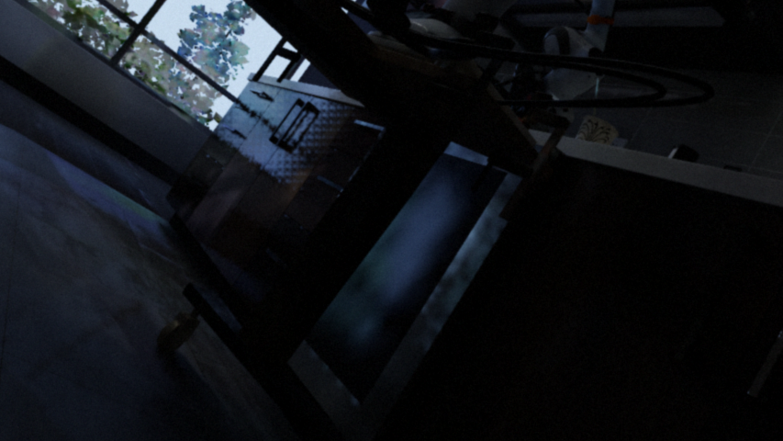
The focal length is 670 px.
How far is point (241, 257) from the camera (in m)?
2.279
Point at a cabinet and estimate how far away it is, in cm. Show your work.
Pixel: (255, 151)
Endpoints: (194, 237), (297, 92)
Span in the image = sqrt((297 - 194)**2 + (237 - 92)**2) = 178 px
Real span ~ 72.6 cm
Distance from the camera = focal length * real span / span in the image = 670 * 72.6 / 178 = 273.3 cm
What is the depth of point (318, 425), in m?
1.132
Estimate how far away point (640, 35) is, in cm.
209.2
